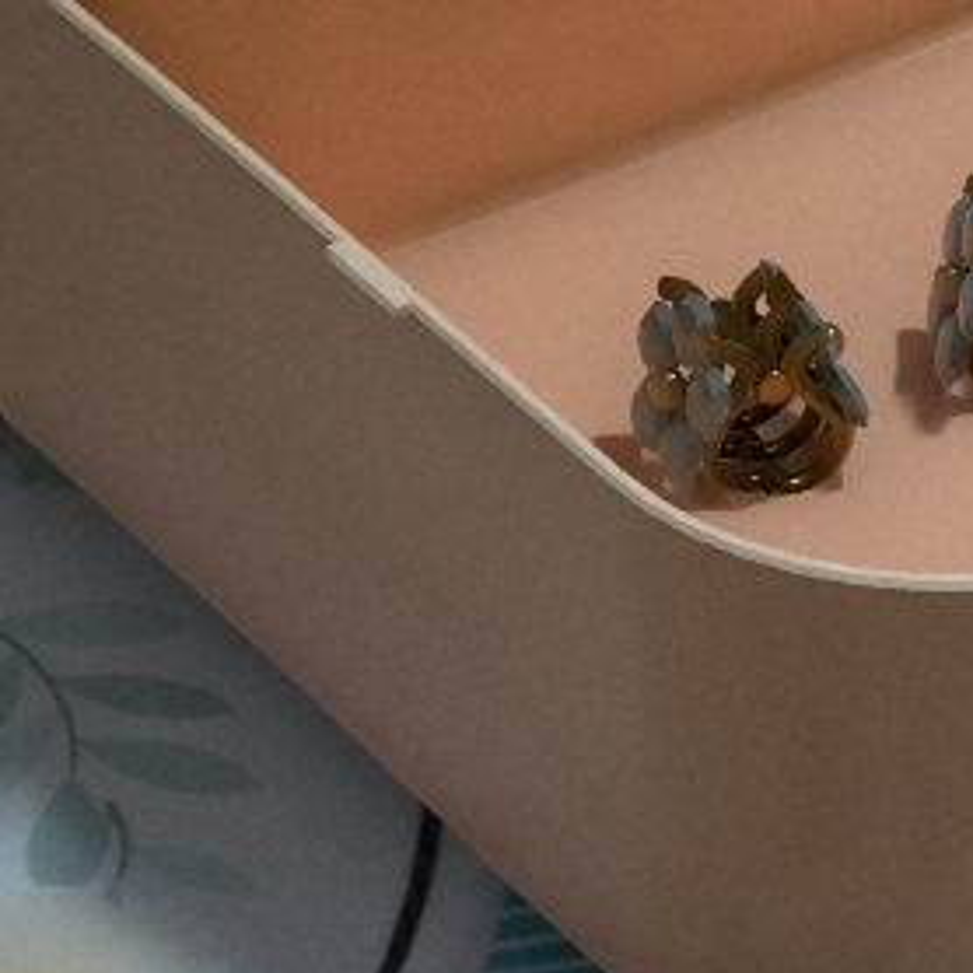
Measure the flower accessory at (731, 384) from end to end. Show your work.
True size ≈ 1.8 cm
Endpoints: (630, 403), (843, 365)
Size in pixels = sqrt((843 - 630)^2 + (403 - 365)^2) = 216 px
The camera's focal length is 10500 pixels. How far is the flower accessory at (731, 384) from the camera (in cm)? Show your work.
Distance from the camera = focal length * true size / size in pixels = 10500 * 1.8 / 216 = 87.5 cm
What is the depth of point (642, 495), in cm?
76.4
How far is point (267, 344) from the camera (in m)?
0.810
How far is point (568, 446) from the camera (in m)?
0.770
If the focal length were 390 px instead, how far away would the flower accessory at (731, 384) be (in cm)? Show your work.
Distance from the camera = focal length * true size / size in pixels = 390 * 1.8 / 216 = 3.2 cm
